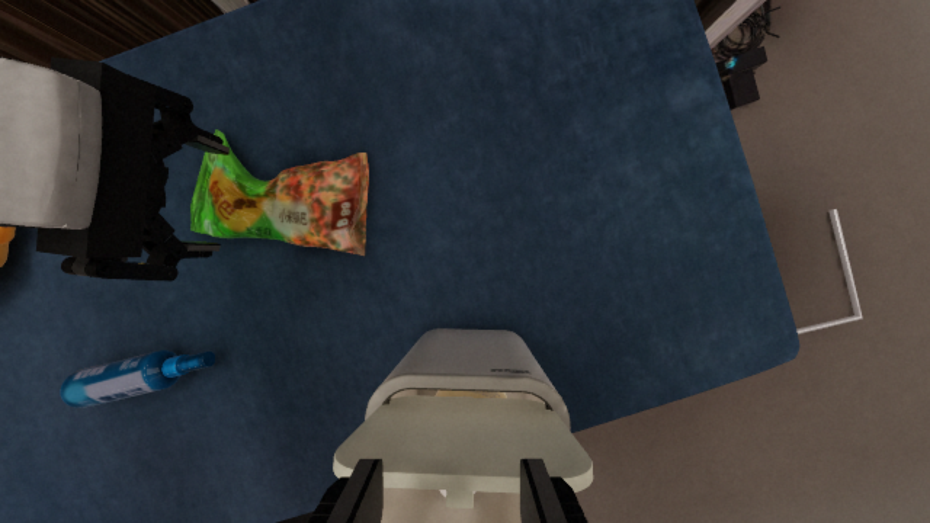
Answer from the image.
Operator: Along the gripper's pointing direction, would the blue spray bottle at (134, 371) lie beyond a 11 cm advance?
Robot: Yes
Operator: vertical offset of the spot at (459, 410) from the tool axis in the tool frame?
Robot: Down 1.2 in
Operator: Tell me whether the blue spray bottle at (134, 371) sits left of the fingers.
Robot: Yes
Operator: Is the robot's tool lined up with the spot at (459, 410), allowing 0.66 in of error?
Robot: No
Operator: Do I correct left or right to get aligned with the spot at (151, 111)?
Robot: Left
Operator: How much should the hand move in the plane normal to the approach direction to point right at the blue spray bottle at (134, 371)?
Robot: Left 14.2 in, down 2.3 in
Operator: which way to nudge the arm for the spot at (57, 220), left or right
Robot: Left
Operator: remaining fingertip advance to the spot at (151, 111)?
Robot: 3.0 in
